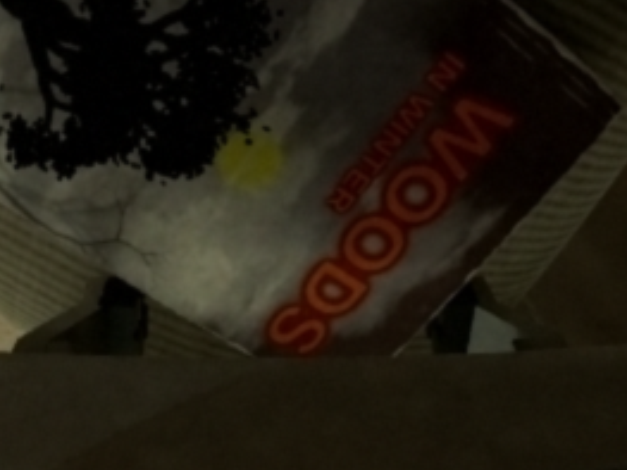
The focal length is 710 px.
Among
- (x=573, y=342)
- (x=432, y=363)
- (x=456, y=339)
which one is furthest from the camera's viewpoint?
(x=573, y=342)

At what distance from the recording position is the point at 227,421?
0.121m

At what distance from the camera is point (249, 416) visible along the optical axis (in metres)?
0.123

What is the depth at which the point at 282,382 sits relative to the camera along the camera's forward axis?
0.429 feet

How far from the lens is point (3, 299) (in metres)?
0.226

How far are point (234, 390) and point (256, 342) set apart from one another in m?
0.049

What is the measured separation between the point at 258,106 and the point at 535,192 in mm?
66

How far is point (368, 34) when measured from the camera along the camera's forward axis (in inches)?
5.55

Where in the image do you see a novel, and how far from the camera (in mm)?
[249,56], 144 mm

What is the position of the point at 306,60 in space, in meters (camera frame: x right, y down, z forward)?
(-0.001, -0.036, 0.144)

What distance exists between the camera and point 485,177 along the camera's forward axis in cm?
15.6

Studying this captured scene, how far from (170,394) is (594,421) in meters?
0.079

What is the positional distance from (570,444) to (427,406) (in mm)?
27

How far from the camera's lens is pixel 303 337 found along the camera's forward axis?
0.177m

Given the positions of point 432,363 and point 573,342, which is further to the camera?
point 573,342

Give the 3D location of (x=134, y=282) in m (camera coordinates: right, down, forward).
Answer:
(-0.044, 0.012, 0.169)

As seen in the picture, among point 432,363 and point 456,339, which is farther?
point 456,339

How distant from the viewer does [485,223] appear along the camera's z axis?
161 millimetres
